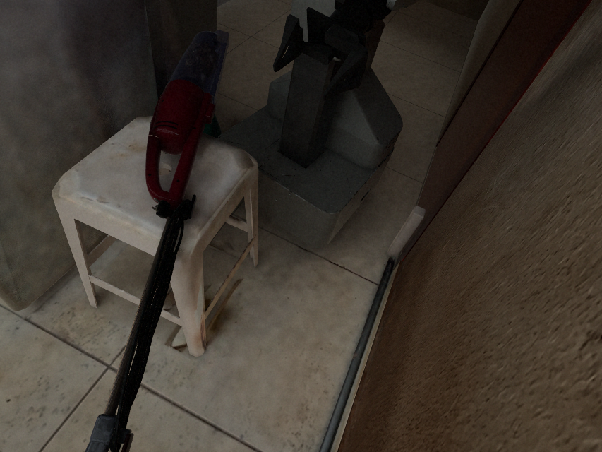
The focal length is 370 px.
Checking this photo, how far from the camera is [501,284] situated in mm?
467

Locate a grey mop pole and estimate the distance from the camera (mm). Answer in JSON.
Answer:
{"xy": [348, 382], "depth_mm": 1047}

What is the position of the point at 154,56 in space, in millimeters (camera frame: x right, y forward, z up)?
(-471, 1192, 547)

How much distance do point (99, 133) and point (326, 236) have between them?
718 mm

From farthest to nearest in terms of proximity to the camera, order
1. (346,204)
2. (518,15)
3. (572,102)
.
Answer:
(518,15) > (346,204) > (572,102)

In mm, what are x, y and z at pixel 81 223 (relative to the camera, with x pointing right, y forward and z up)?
(-609, 1030, 7)

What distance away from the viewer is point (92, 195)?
0.725 meters

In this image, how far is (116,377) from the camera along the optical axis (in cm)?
56.7

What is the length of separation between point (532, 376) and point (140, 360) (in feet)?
1.693

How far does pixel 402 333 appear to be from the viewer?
0.829 metres

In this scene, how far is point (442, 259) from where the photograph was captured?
2.602ft

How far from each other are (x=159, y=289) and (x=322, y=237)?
0.701 m

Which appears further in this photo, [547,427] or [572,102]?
[572,102]

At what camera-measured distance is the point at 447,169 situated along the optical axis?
4.143ft

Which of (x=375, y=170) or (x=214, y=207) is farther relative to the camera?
(x=375, y=170)

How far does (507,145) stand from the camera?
2.339 ft

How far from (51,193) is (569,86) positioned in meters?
1.066

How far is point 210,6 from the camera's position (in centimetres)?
134.2
